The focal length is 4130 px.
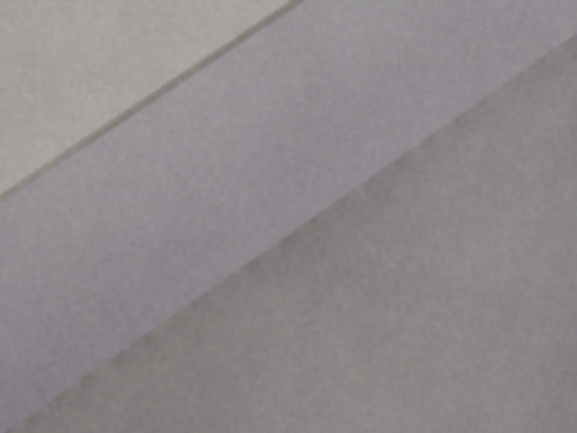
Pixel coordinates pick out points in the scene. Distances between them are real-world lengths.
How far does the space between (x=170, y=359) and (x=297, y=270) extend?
0.02 m

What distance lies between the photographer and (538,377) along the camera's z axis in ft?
1.98

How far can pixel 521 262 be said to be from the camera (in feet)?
1.91

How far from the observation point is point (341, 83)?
481 millimetres

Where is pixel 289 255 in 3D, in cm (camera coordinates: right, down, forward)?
(0.0, 0.5, 53.8)

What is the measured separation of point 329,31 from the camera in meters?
0.47

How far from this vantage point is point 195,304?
1.737 ft

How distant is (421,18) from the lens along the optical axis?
0.48 metres

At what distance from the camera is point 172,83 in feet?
1.50

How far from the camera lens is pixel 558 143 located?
56.9cm

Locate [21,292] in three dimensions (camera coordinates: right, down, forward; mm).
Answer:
(-30, 8, 460)

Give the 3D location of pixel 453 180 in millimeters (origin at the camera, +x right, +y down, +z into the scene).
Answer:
(22, -5, 556)

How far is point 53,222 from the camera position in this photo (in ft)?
1.50
